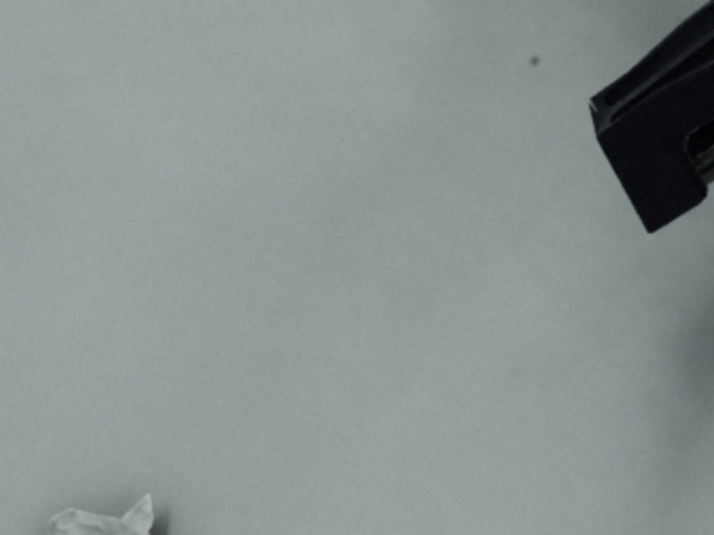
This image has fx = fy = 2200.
distance from camera to point (450,122): 59.3 cm.
camera-to-point (62,226) distance: 63.3 cm.
point (646,159) camera depth: 32.7 cm.
camera range to point (606,262): 55.7 cm.
